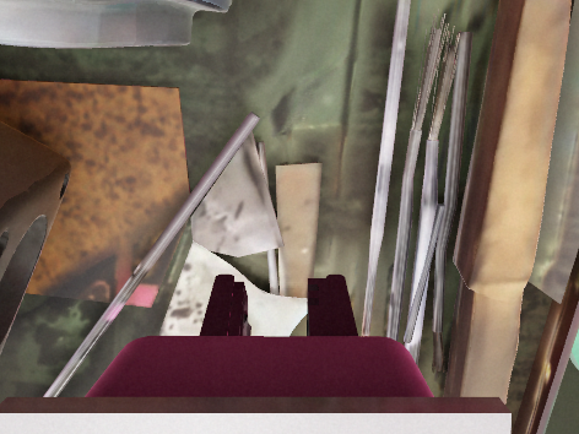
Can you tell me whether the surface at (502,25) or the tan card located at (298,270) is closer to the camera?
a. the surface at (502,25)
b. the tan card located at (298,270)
a
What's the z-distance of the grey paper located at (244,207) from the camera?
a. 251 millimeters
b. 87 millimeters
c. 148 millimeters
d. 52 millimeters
a
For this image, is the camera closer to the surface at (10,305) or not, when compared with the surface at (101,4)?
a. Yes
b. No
b
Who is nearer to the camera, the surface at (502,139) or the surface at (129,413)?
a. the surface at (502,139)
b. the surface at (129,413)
b
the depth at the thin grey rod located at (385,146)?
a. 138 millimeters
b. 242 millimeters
b
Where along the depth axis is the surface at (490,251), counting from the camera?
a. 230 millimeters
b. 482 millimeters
a
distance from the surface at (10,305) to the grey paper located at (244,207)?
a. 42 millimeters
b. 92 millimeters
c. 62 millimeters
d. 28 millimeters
b
